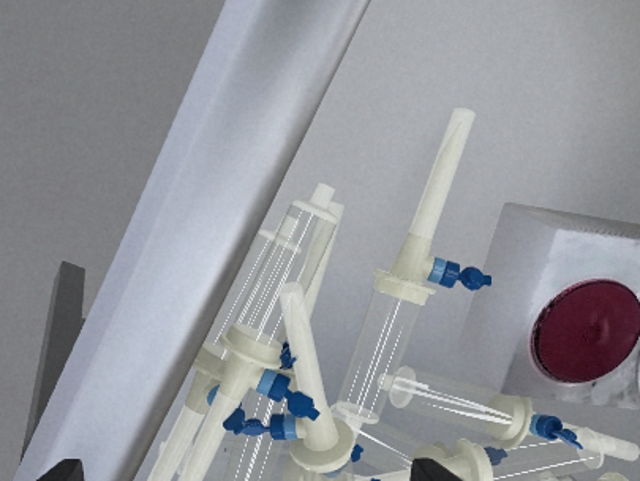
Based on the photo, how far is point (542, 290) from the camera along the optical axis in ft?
0.679

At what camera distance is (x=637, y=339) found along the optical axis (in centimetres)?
21.8

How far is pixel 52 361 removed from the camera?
75.2 cm

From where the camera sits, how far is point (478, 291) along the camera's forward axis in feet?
0.766

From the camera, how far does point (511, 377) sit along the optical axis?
0.213 metres

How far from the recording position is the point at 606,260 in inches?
8.24

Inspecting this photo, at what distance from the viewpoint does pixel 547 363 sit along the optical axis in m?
0.212

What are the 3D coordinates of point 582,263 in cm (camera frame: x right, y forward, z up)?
(6.8, 20.8, -0.7)

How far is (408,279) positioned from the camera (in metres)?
0.210

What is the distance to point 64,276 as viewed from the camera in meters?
1.002
